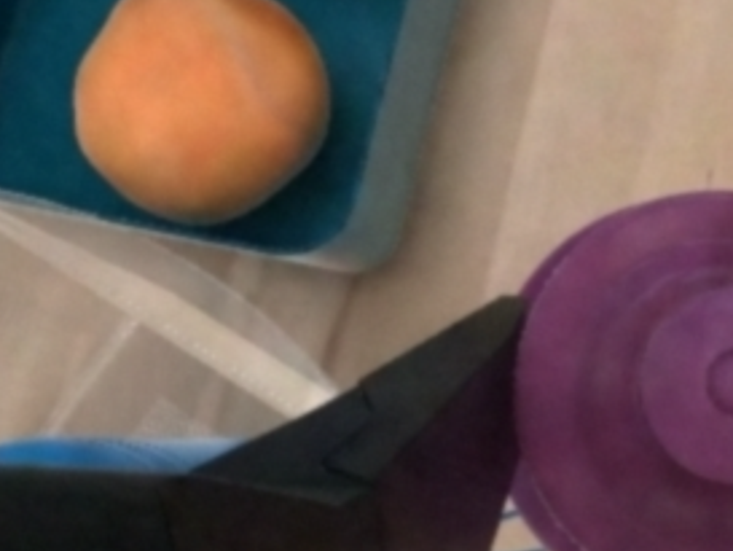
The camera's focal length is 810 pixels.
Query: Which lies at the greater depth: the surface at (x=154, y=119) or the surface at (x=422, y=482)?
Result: The surface at (x=154, y=119).
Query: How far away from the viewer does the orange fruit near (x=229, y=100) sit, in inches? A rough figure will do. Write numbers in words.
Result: Eleven inches.
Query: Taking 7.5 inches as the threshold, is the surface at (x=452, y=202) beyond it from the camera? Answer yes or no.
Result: Yes.
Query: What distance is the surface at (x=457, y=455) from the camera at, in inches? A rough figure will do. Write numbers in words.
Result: Three inches.
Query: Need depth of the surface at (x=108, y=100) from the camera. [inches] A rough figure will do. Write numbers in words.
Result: Eleven inches.
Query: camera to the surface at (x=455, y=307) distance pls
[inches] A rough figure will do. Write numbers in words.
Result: Twelve inches.
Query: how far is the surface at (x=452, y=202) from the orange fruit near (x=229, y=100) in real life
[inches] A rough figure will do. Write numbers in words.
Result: Three inches.
